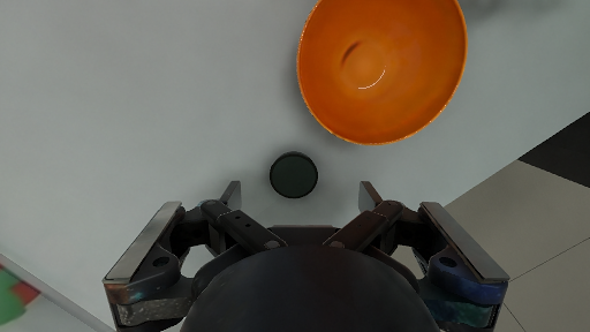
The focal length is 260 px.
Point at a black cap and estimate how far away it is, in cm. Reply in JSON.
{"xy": [297, 174], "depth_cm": 24.7}
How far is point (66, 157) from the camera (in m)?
0.253
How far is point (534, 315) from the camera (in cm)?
129.6
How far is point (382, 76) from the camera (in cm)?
22.4
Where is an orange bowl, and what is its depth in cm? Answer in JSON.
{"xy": [408, 45], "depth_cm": 20.7}
